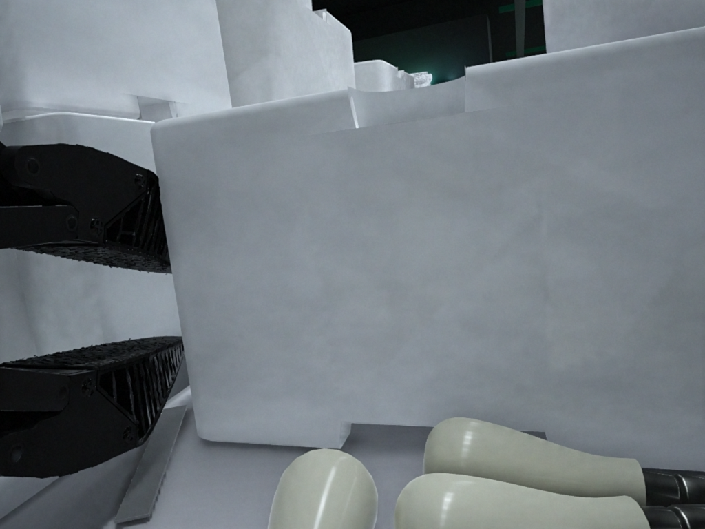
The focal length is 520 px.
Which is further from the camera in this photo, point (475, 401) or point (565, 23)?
point (565, 23)

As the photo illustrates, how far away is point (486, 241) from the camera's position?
0.13m

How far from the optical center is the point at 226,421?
0.17 meters

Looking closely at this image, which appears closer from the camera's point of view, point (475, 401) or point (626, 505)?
point (626, 505)

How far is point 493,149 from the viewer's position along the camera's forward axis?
0.423 ft

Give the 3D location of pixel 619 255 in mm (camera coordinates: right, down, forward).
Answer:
(64, -2, 125)

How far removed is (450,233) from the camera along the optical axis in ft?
0.45

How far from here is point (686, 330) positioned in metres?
0.12

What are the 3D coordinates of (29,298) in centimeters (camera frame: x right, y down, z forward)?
(-13.1, 1.4, 21.0)

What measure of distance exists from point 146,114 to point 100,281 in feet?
0.39

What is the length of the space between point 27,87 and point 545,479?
0.21m

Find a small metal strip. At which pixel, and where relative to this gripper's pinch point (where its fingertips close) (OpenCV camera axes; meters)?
(151, 470), offset (0.006, 0.048, -0.041)

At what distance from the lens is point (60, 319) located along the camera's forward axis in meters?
0.21

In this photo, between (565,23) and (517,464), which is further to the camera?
(565,23)

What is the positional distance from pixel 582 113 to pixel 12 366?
0.15 m

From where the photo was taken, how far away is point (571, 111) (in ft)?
0.40

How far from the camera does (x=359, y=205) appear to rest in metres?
0.14

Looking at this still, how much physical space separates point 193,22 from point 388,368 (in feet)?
0.82
